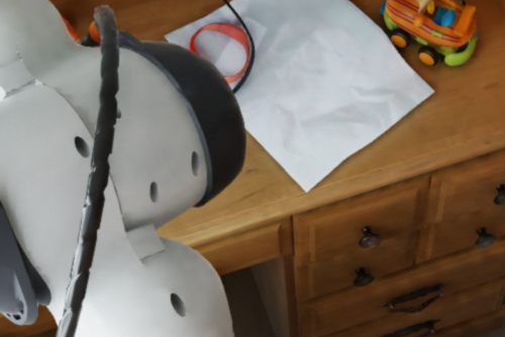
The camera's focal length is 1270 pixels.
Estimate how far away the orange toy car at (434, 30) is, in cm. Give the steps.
Real size ≈ 10.5 cm
Edge pixels: (391, 30), (476, 30)
Apparent size = 476 − 391 = 85 px
Depth = focal length × real size ÷ apparent size = 1270 × 10.5 ÷ 85 = 156.9 cm
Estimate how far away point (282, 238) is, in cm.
159.1
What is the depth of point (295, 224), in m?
1.564
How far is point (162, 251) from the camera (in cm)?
75.5
